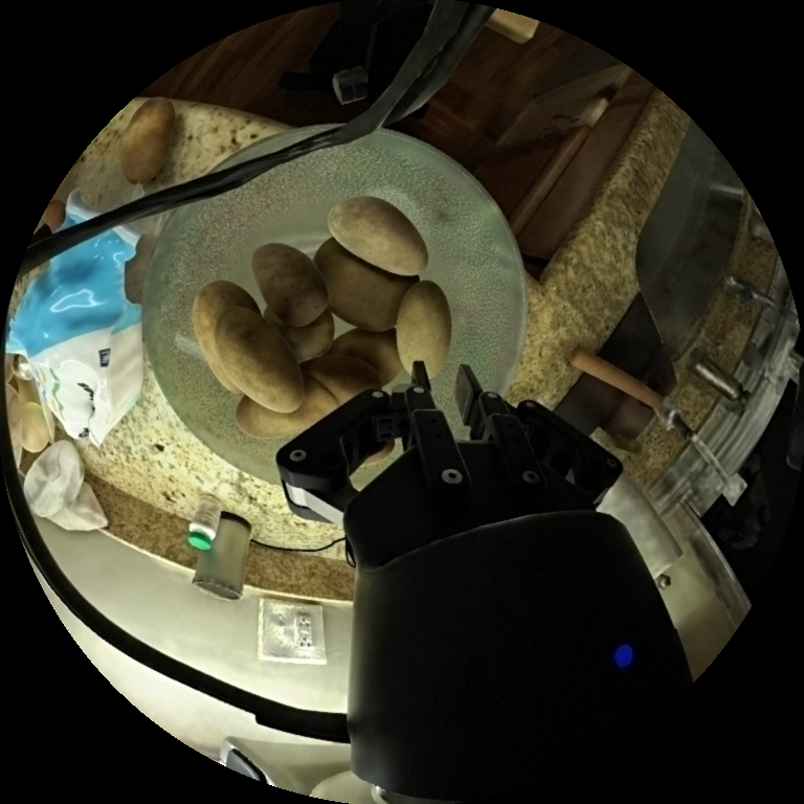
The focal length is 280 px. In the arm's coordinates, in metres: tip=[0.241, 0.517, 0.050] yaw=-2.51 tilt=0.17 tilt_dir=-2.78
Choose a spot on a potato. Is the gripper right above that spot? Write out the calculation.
Potato: pixel (419, 318)
Going straight down, the gripper lands at: (419, 344)
Offset right in the picture ≈ -0.002 m
Offset up in the picture ≈ 0.020 m
Picture right, in the arm's axes = (cos(yaw), sin(yaw)) = (cos(-2.51), sin(-2.51)) = (-0.807, -0.590)
Picture up, in the arm's axes = (-sin(yaw), cos(yaw)) = (0.590, -0.807)
Move = offset right × picture right + offset up × picture up = -0.002 × (-0.807, -0.590) + 0.020 × (0.590, -0.807) = (0.013, -0.015) m
New position = tip + move = (0.241, 0.517) + (0.013, -0.015) = (0.254, 0.502) m
Length of the move = √(0.013² + (-0.015)²) = 0.01985 m
Lined up (within 0.02 m)? 0.01985 < 0.02, so yes
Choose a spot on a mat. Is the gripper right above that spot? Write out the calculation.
Mat: pixel (638, 325)
Going straight down, the gripper lands at: (419, 344)
Offset right in the picture ≈ 0.383 m
Offset up in the picture ≈ 0.037 m
Picture right, in the arm's axes = (cos(yaw), sin(yaw)) = (cos(-2.51), sin(-2.51)) = (-0.807, -0.590)
Picture up, in the arm's axes = (-sin(yaw), cos(yaw)) = (0.590, -0.807)
Move = offset right × picture right + offset up × picture up = 0.383 × (-0.807, -0.590) + 0.037 × (0.590, -0.807) = (-0.287, -0.256) m
New position = tip + move = (0.241, 0.517) + (-0.287, -0.256) = (-0.046, 0.261) m
Length of the move = √((-0.287)² + (-0.256)²) = 0.385 m
Lined up (within 0.02 m)? 0.385 ≥ 0.02, so no
